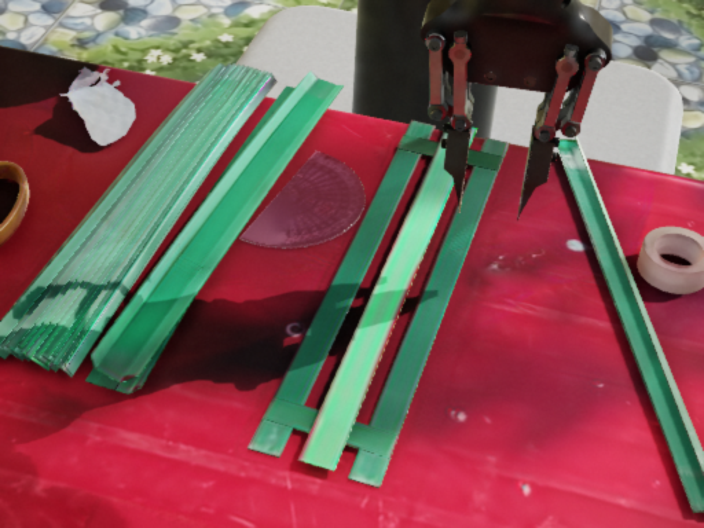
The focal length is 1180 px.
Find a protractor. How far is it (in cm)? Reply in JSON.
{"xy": [330, 183], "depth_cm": 74.1}
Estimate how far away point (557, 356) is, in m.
0.640
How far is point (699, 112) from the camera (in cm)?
172.2
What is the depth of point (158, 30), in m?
1.804
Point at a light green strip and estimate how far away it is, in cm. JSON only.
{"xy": [358, 365], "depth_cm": 62.1}
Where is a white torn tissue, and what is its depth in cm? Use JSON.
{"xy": [105, 99], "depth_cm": 78.5}
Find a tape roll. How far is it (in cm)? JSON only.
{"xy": [678, 278], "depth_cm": 67.3}
